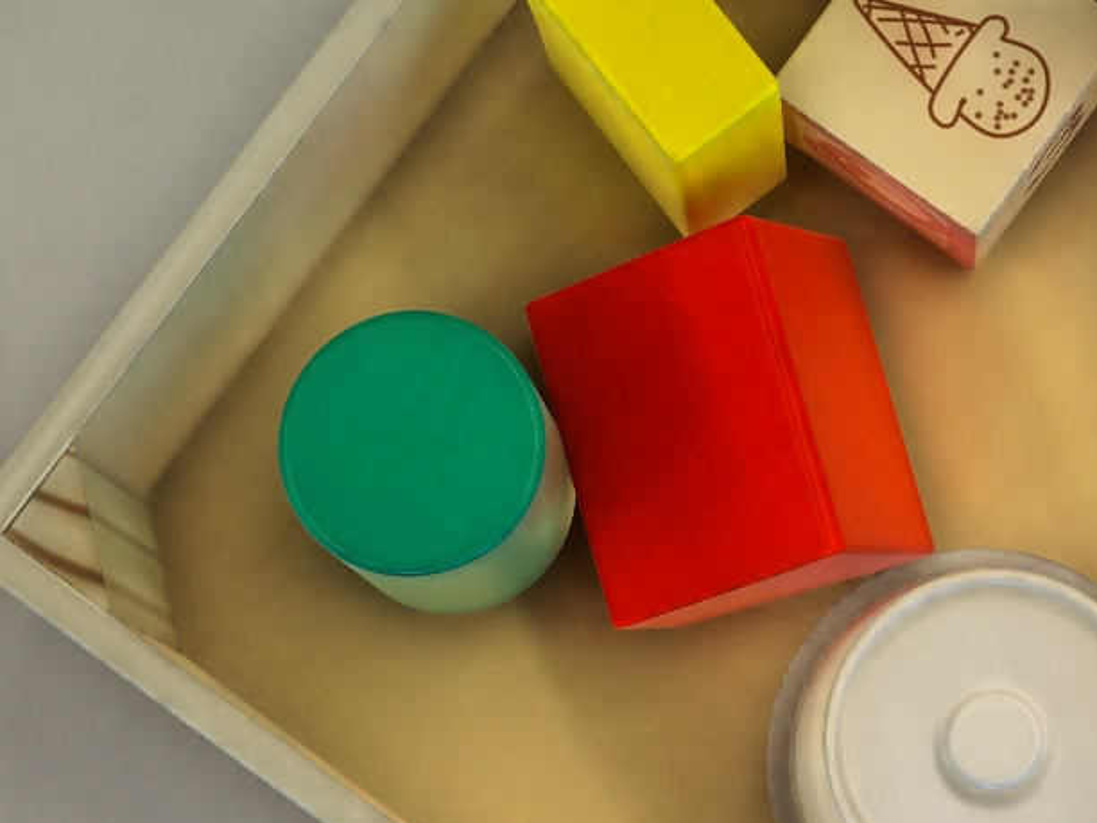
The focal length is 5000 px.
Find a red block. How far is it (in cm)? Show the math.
Location: (699, 370)
Endpoints: (675, 242), (777, 598)
Apparent size = √((777 - 675)² + (598 - 242)²) = 370 px
Real size ≈ 4.3 cm
Distance = focal length × real size / apparent size = 5000 × 4.3 / 370 = 58.1 cm
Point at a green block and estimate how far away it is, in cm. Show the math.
Location: (418, 429)
Endpoints: (337, 555), (523, 369)
Apparent size = √((523 - 337)² + (555 - 369)²) = 263 px
Real size ≈ 2.8 cm
Distance = focal length × real size / apparent size = 5000 × 2.8 / 263 = 53.2 cm
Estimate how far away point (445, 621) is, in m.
0.592
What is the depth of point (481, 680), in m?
0.591
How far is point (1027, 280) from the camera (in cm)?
59.3
